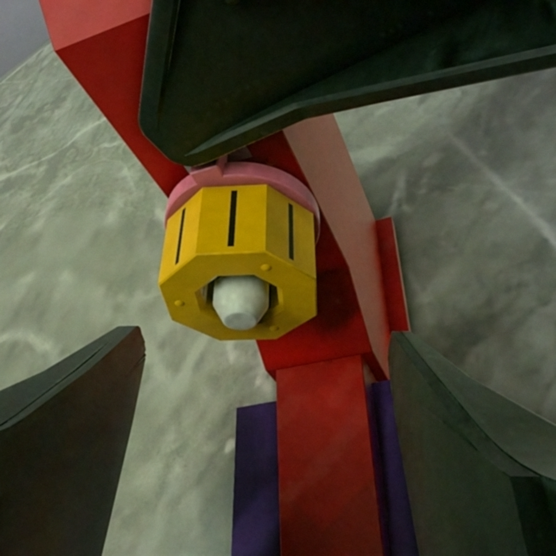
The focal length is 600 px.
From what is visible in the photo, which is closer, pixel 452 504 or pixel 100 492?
pixel 452 504

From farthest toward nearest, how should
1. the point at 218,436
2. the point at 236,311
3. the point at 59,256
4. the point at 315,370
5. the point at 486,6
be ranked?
the point at 59,256 → the point at 218,436 → the point at 315,370 → the point at 236,311 → the point at 486,6

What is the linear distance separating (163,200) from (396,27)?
209 millimetres

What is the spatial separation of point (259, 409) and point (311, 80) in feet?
0.322

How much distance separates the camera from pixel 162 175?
12.5 cm

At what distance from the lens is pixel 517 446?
8.0cm

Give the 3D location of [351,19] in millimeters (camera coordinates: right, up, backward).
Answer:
(11, 38, -89)

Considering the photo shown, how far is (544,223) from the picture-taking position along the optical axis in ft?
0.663

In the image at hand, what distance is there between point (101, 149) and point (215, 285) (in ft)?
0.792

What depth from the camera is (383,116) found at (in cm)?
26.2

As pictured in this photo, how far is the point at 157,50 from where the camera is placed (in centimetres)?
9.2

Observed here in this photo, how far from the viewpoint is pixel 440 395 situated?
10.3 centimetres

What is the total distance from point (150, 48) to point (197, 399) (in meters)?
0.146

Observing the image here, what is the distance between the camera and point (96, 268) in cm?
27.6

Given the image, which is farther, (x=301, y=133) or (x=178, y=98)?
(x=301, y=133)

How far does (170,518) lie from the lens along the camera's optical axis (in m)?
0.192

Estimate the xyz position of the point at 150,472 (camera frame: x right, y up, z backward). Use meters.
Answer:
(-0.044, -0.066, -0.205)
